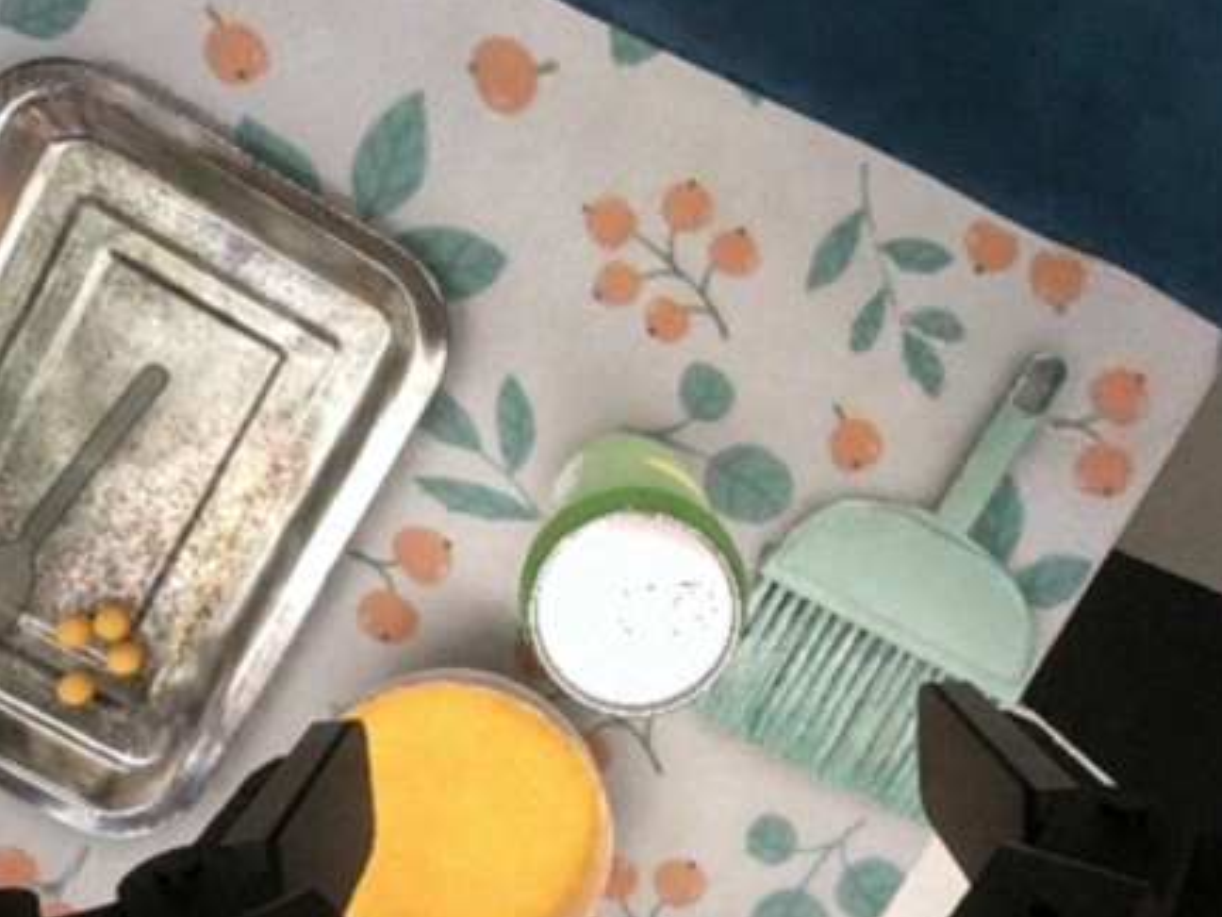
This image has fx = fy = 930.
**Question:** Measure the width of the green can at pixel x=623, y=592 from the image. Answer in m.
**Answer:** Probably around 0.054 m.

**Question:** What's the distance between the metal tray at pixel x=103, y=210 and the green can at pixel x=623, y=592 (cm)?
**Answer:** approx 25.7 cm

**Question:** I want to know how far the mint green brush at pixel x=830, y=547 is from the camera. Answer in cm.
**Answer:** It's 35.8 cm away.

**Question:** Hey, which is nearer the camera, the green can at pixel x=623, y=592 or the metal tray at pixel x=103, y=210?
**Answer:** It's the green can.

